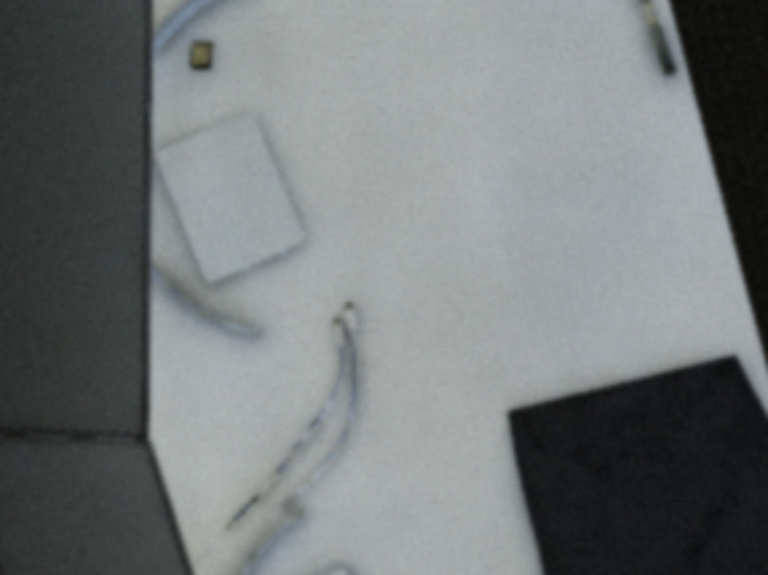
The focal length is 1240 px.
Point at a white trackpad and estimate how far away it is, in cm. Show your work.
Location: (236, 191)
Edge pixels: (203, 134), (257, 264)
Size in the image = sqrt((257 - 203)**2 + (264 - 134)**2) = 141 px
Real size ~ 15.8 cm
Depth = focal length * real size / size in the image = 1240 * 15.8 / 141 = 139.0 cm
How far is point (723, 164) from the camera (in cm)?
209.7
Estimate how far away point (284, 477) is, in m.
1.279
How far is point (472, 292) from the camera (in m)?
1.309
